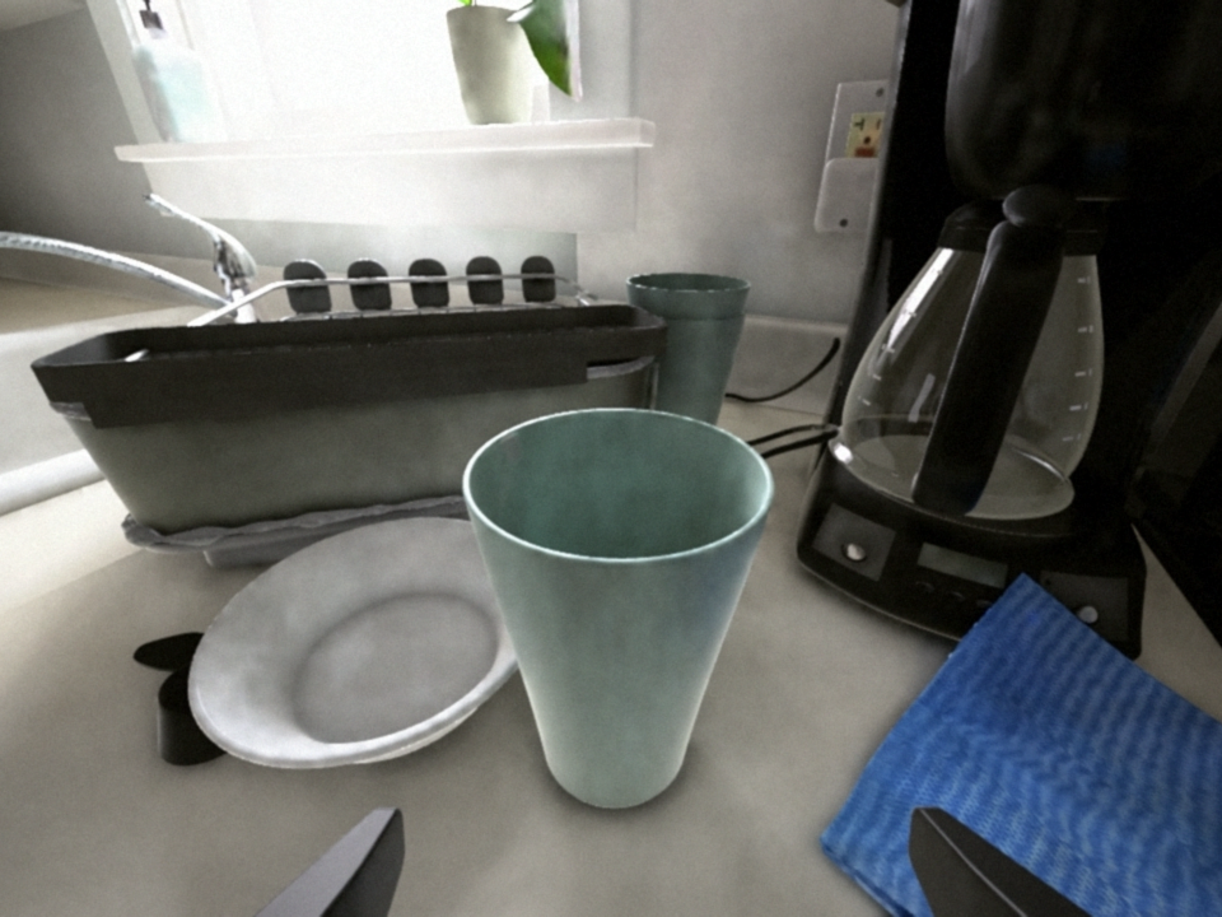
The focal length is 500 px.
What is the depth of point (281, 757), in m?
0.159
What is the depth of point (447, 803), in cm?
18.4
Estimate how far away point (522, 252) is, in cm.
64.4
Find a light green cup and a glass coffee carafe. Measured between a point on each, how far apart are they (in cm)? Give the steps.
Light green cup: at (612, 518), depth ≈ 20.1 cm
Glass coffee carafe: at (926, 396), depth ≈ 27.0 cm
Difference across the image ≈ 17.9 cm
Depth difference = 27.0 - 20.1 = 6.9 cm
Total distance = sqrt(difference across the image^2 + depth difference^2) = sqrt(17.9^2 + 6.9^2) = 19.2 cm
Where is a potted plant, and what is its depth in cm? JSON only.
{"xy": [494, 84], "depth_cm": 54.7}
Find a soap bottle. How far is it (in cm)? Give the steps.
Position in the image: (187, 94)
Edge pixels: (140, 85), (205, 62)
Size in pixels = sqrt((205 - 140)^2 + (85 - 62)^2) = 69 px
Actual size ≈ 10.1 cm
Distance = focal length * actual size / size in pixels = 500 * 10.1 / 69 = 73.2 cm
